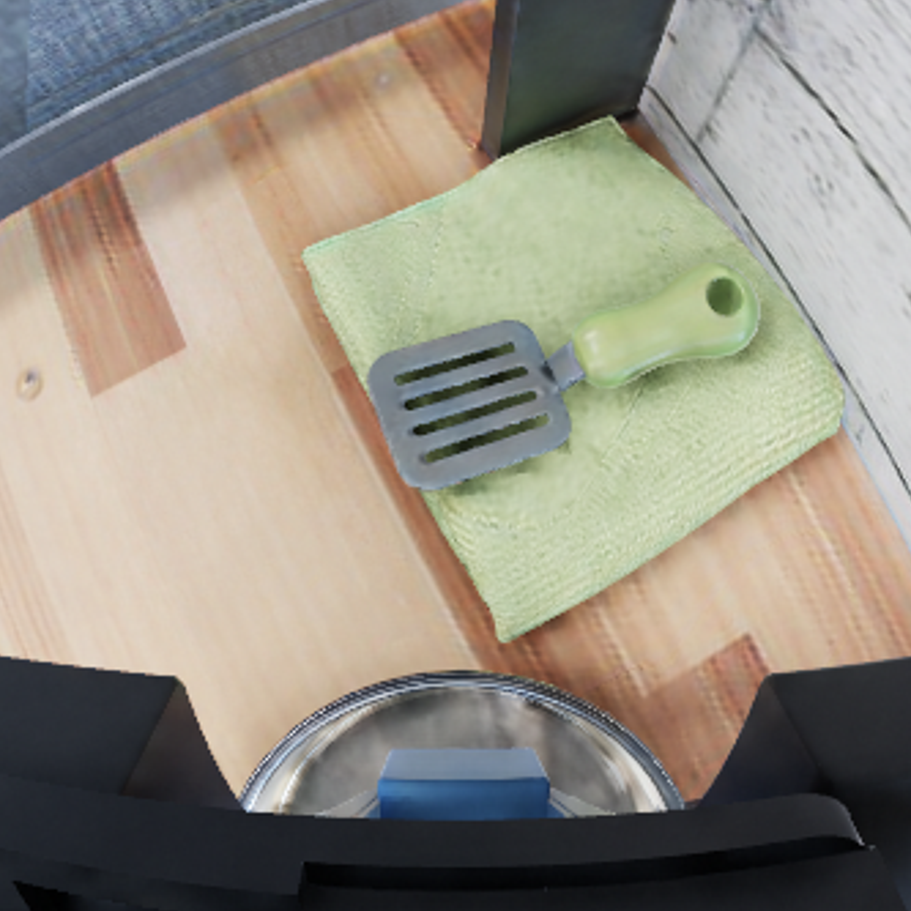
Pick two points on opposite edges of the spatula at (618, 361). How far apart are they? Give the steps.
Physical span ≈ 8.8 cm
Edges: (383, 429), (757, 322)
Apparent span = √((757 - 383)² + (429 - 322)²) = 389 px
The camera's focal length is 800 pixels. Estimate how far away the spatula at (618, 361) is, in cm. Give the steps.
Depth = focal length × physical span / apparent span = 800 × 8.8 / 389 = 18.1 cm
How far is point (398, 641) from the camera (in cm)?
18.1
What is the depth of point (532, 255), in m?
0.199
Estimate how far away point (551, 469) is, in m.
0.184
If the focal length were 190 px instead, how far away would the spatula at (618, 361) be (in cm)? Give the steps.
Depth = focal length × physical span / apparent span = 190 × 8.8 / 389 = 4.3 cm
